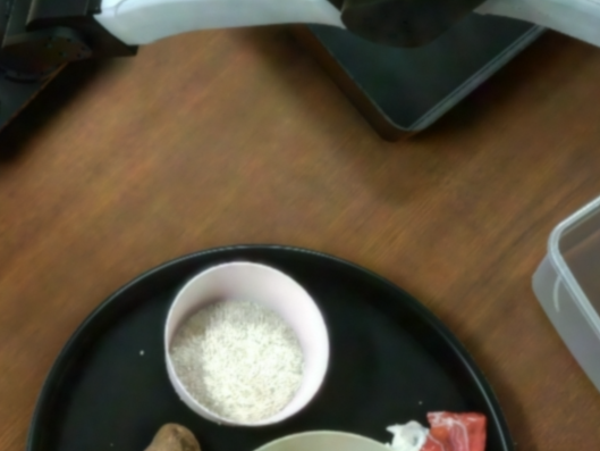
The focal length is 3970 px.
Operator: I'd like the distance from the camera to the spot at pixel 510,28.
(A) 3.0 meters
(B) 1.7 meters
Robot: A
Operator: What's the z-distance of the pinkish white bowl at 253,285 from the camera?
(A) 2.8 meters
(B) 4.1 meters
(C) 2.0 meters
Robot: A
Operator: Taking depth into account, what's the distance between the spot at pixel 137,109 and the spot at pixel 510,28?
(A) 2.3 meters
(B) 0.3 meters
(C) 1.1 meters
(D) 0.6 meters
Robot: B
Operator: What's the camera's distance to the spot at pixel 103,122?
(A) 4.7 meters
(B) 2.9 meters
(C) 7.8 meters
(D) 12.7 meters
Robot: B
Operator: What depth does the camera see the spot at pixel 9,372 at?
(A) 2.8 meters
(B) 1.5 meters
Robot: A
